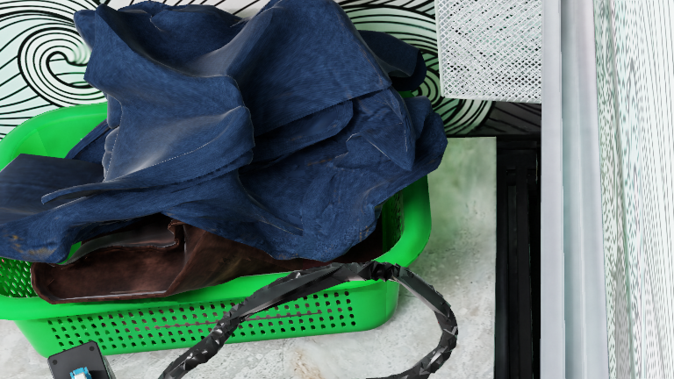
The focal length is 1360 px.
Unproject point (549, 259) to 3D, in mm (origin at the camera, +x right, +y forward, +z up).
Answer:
(91, 585, -30)

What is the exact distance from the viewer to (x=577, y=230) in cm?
60.6

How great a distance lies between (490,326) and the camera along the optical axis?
1109 millimetres

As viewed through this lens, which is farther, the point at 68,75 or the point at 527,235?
the point at 68,75

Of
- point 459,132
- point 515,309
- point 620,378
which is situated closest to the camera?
point 620,378

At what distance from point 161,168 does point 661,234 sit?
2.249ft

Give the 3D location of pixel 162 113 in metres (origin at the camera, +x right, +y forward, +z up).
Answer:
(-0.139, 1.084, 0.060)

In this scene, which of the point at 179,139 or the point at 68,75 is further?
the point at 68,75

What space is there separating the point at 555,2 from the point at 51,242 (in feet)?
1.33

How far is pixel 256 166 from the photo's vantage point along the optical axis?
1062 millimetres

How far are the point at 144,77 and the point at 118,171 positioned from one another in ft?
0.27

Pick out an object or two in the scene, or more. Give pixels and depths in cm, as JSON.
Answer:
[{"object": "dark blue cloth", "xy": [319, 108], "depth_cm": 107.0}]

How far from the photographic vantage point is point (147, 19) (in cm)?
113.3

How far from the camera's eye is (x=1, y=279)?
3.693 feet

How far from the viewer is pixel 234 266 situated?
1039 millimetres

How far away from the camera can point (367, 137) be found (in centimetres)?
103.4

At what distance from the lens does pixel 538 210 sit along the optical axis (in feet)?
4.18

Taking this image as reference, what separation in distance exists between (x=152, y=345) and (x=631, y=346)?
61.2 centimetres
